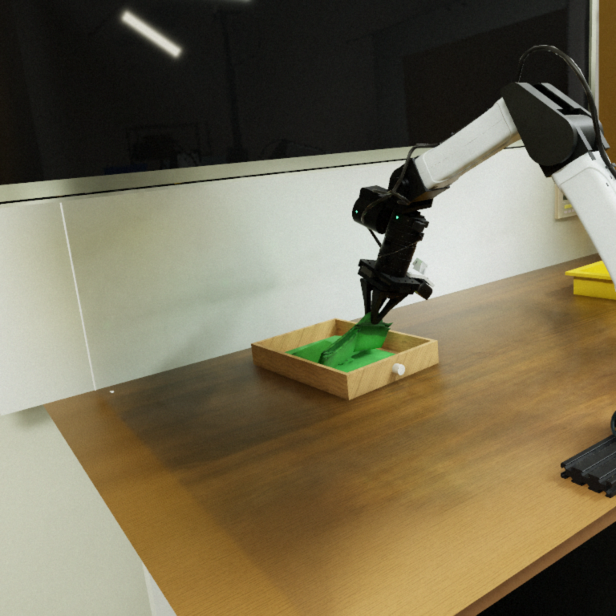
Question: Which sits closer to the camera, the box near (386,370) or the surface at (251,563), in this frame?
Answer: surface at (251,563)

Question: I need the actual distance from the surface at (180,403) to the surface at (602,401), not the on-screen one. Give it in millimeters.
Answer: 663

Question: Is the surface at (557,44) in front of the surface at (602,401), as seen from the camera? Yes or no?
Answer: No.

